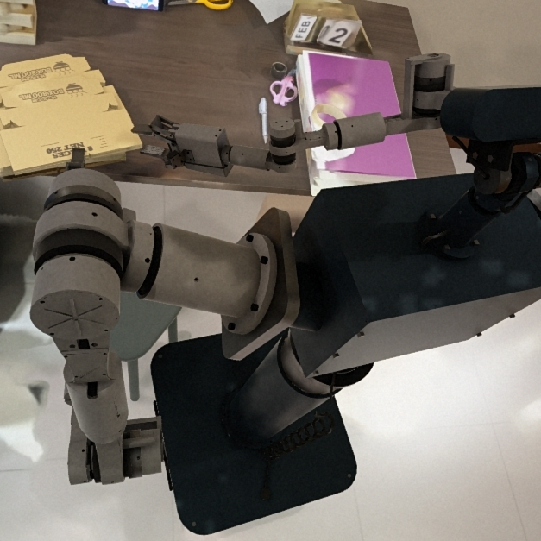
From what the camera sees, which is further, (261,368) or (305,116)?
(305,116)

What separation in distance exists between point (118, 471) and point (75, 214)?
39.5 cm

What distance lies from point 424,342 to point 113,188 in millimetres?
446

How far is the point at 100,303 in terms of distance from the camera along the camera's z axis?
1.412 feet

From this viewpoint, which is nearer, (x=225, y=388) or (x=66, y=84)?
(x=66, y=84)

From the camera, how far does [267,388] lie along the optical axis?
3.482 feet

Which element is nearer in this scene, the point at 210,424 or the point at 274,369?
the point at 274,369

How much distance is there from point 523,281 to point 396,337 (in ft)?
0.50

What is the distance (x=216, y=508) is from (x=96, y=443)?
2.758 feet

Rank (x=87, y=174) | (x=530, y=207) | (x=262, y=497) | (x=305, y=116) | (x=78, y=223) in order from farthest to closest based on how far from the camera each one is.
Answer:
(x=262, y=497), (x=305, y=116), (x=530, y=207), (x=87, y=174), (x=78, y=223)

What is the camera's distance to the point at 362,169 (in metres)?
1.24

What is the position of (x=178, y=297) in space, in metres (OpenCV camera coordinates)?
(-0.095, 0.027, 0.517)

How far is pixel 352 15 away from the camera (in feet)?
4.62

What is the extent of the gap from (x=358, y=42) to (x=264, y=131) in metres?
0.45

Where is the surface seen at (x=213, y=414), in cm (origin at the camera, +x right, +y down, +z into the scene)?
(-16.4, 41.3, 145.2)

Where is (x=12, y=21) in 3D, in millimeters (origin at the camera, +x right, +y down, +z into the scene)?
(-599, -579, 1162)

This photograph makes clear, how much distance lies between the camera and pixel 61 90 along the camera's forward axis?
3.582ft

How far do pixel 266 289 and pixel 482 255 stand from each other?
0.25m

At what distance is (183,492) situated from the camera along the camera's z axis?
1343 mm

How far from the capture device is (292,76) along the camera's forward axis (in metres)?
1.39

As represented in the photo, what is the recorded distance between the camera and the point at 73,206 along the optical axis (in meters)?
0.47

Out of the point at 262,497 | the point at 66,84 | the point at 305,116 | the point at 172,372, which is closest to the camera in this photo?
the point at 66,84

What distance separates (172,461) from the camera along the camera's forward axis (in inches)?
53.96
